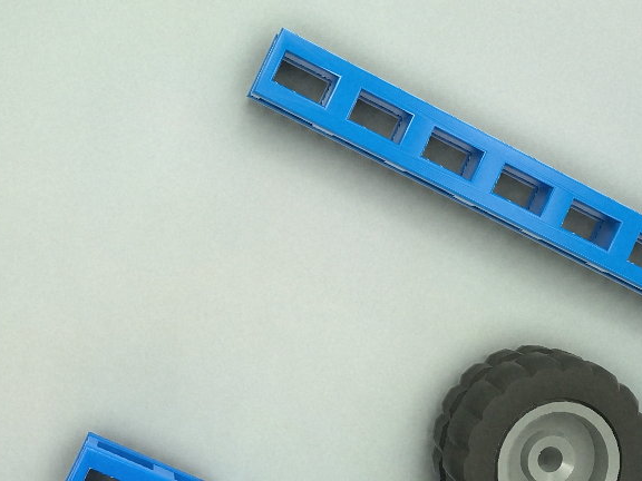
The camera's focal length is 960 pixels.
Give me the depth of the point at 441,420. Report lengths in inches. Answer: I'd say 5.6 in.
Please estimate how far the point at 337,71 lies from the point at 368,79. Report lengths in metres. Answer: The distance is about 0.004 m.
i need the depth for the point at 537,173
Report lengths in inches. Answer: Approximately 5.4 in.
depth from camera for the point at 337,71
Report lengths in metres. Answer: Roughly 0.131 m.
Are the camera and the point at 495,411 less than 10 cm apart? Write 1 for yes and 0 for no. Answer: 0
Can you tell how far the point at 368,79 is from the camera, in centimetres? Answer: Estimated at 13.2 cm.
